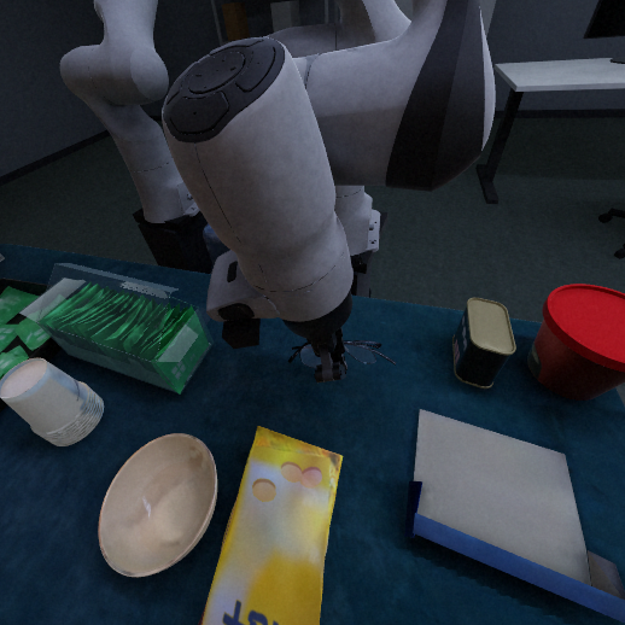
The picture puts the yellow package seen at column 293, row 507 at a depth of 13.1 inches.
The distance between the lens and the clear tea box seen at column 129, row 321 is 16.0 inches.
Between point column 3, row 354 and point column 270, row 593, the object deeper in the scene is point column 3, row 354.
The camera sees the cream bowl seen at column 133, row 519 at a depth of 14.6 inches.
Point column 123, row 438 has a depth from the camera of 17.3 inches.
